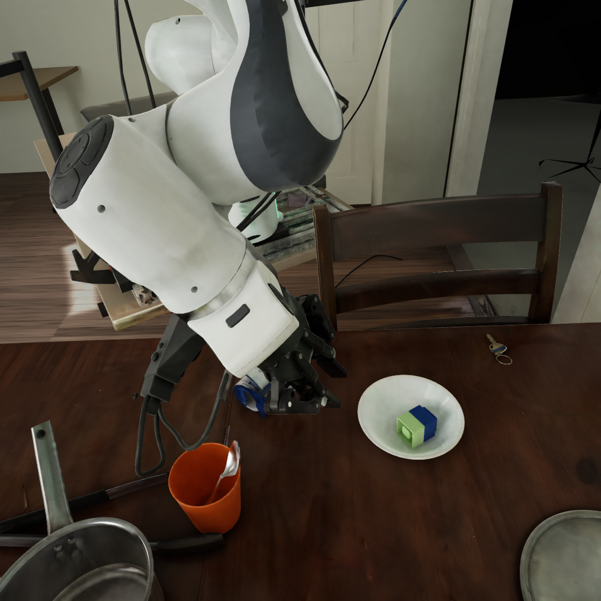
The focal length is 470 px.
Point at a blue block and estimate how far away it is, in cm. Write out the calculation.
Pixel: (429, 430)
Endpoints: (418, 405), (433, 436)
Size in pixels = √((433 - 418)² + (436 - 405)²) = 34 px
Physical size ≈ 4.4 cm
Depth = focal length · physical size / size in pixels = 470 · 4.4 / 34 = 60.8 cm
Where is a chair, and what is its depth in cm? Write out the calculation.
Pixel: (437, 227)
Endpoints: (317, 272), (559, 251)
Size in pixels = √((559 - 317)² + (272 - 251)²) = 243 px
Physical size ≈ 40.5 cm
Depth = focal length · physical size / size in pixels = 470 · 40.5 / 243 = 78.3 cm
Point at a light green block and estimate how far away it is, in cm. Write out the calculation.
Pixel: (413, 429)
Endpoints: (397, 416), (423, 442)
Size in pixels = √((423 - 397)² + (442 - 416)²) = 37 px
Physical size ≈ 4.8 cm
Depth = focal length · physical size / size in pixels = 470 · 4.8 / 37 = 61.0 cm
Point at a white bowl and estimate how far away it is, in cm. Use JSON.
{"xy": [405, 397], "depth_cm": 66.3}
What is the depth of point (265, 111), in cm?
30.4
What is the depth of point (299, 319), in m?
0.429
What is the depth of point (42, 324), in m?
2.096
